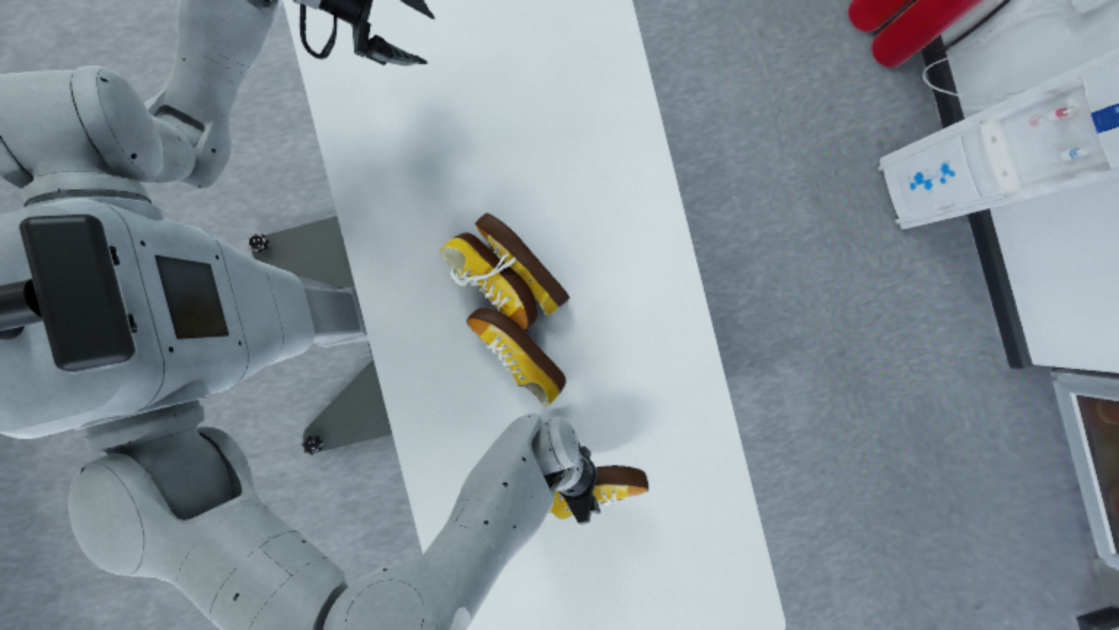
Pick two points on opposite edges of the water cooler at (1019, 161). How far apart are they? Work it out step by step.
Real span ≈ 27.9 cm
Opposite edges: (993, 106), (1035, 196)
Span in pixels = √((1035 - 993)² + (196 - 106)²) = 99 px
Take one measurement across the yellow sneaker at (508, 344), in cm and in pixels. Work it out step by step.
Real span ≈ 23.0 cm
Opposite edges: (476, 309), (556, 396)
Span in pixels = √((556 - 476)² + (396 - 309)²) = 118 px
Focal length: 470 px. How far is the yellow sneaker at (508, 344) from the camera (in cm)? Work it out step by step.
Depth = focal length · real span / span in pixels = 470 · 23.0 / 118 = 91.6 cm
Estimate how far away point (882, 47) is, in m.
1.753
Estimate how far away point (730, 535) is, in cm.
100.5
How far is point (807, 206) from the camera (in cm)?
179.3
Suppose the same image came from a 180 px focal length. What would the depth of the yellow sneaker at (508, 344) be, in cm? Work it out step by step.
Depth = focal length · real span / span in pixels = 180 · 23.0 / 118 = 35.1 cm
